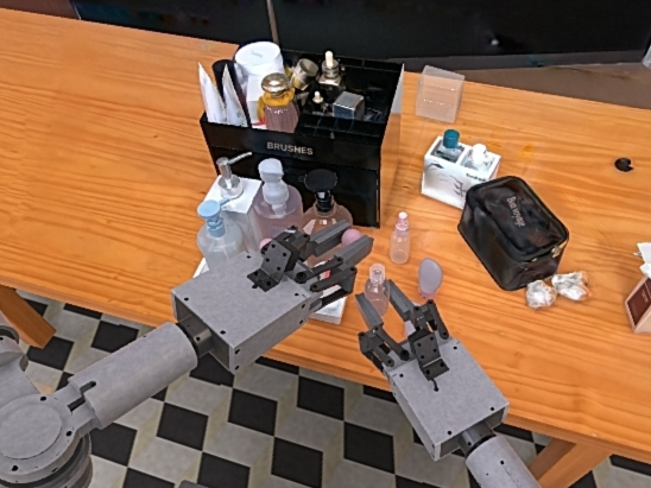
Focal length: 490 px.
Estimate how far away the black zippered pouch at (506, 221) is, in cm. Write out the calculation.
Real span ~ 19.8 cm
Edge pixels: (478, 184), (548, 278)
Span in the image = sqrt((548 - 478)**2 + (278 - 184)**2) = 117 px
Distance from the camera = focal length * real span / span in the image = 490 * 19.8 / 117 = 82.9 cm
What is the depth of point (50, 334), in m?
1.595
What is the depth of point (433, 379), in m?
0.510
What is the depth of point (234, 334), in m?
0.420
